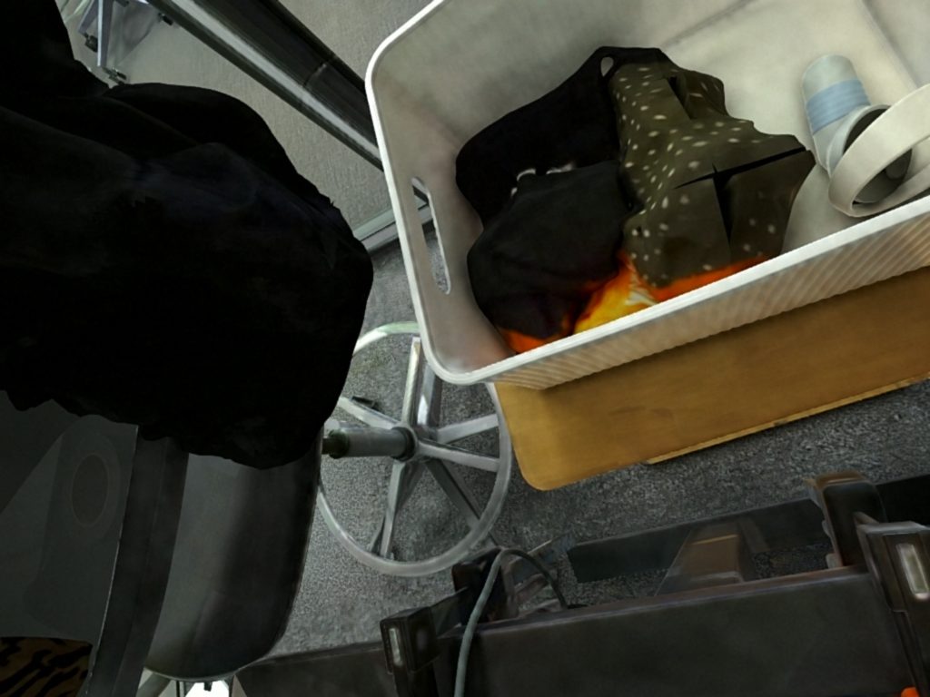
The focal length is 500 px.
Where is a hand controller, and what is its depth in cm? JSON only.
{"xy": [844, 112], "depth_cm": 35.7}
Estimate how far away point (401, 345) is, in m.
1.39
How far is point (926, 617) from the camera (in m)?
0.17
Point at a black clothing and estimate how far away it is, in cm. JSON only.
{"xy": [538, 261], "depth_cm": 39.3}
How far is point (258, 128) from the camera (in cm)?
39.3
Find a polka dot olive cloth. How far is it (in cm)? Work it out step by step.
Position in the image: (725, 198)
Edge pixels: (620, 178), (812, 169)
Span in the image = √((812 - 620)² + (178 - 169)²) = 192 px
Actual span ≈ 12.8 cm
Depth = focal length × actual span / span in the image = 500 × 12.8 / 192 = 33.3 cm
